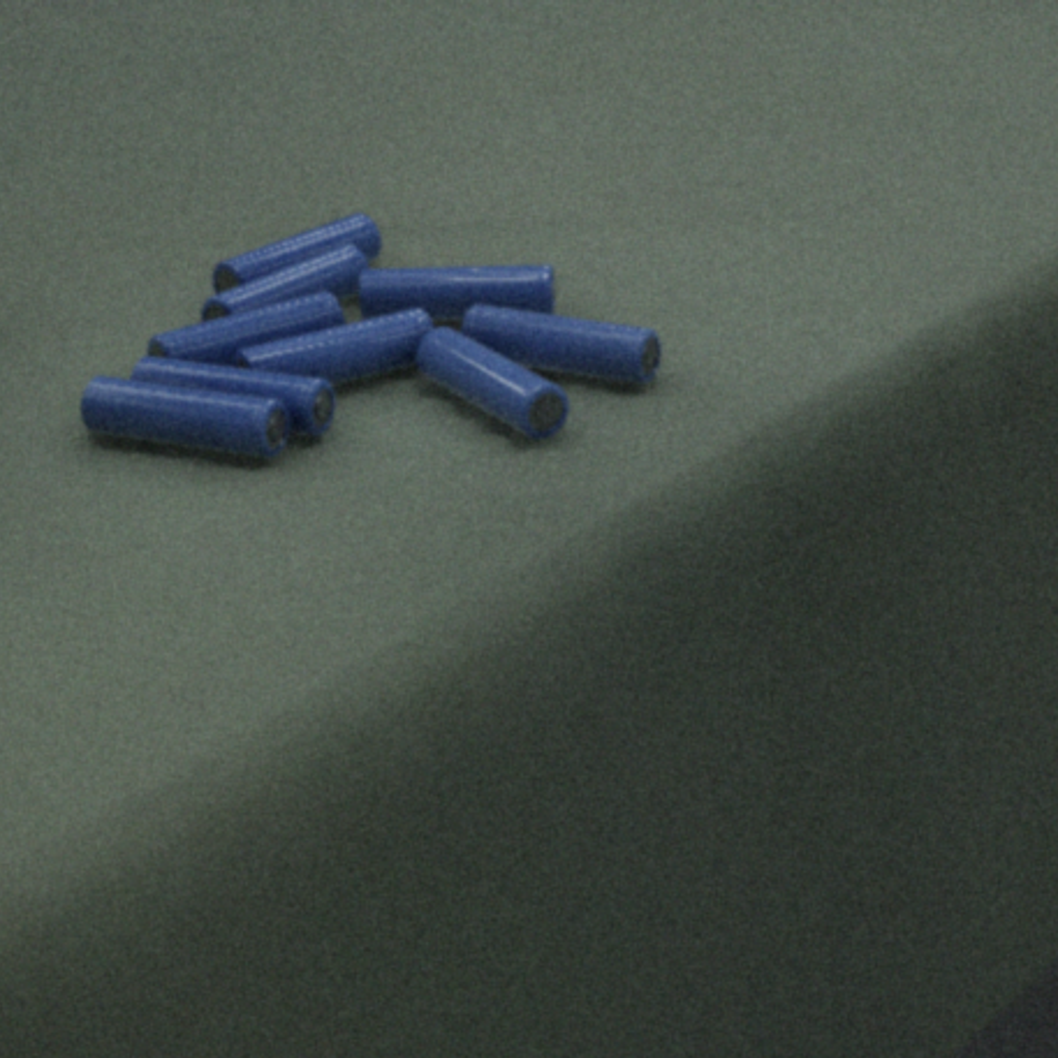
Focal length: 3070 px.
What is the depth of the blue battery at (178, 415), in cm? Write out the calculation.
True size ≈ 6.7 cm
Edges: (81, 401), (289, 431)
Apparent size = √((289 − 81)² + (431 − 401)²) = 210 px
Depth = focal length × true size ÷ apparent size = 3070 × 6.7 ÷ 210 = 97.9 cm
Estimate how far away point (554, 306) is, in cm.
104.3
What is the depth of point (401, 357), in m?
0.99
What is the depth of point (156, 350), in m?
0.99
